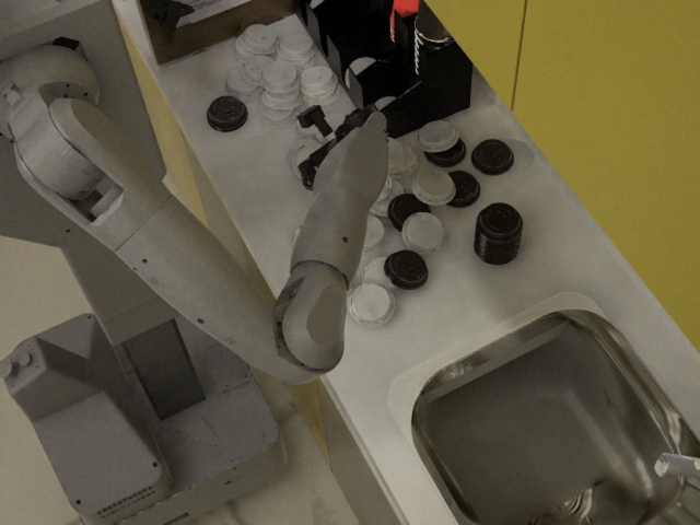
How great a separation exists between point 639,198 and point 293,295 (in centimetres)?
62.8

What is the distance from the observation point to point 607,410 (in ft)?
6.431

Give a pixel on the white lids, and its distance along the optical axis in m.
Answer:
[269, 39], 2.264 m

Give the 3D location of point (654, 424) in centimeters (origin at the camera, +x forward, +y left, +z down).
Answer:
(182.8, -52.1, 27.8)

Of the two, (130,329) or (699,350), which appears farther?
(130,329)

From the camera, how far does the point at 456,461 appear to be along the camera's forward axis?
1975 millimetres

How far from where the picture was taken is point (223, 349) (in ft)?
8.690

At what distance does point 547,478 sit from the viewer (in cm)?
196.0

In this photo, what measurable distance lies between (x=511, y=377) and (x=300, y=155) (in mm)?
592

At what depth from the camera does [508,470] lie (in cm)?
196.9

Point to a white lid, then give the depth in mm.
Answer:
(366, 307), 1925 mm

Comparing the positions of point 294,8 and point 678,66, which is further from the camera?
point 294,8

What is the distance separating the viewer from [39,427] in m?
2.320

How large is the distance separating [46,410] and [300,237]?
94.8cm

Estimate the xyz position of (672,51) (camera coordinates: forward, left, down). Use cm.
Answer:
(95.0, -28.6, -18.7)

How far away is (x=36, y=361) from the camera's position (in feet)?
7.184

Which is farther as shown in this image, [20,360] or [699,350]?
[20,360]

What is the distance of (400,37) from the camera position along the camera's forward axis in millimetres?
2071

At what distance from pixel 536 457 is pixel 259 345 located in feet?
2.381
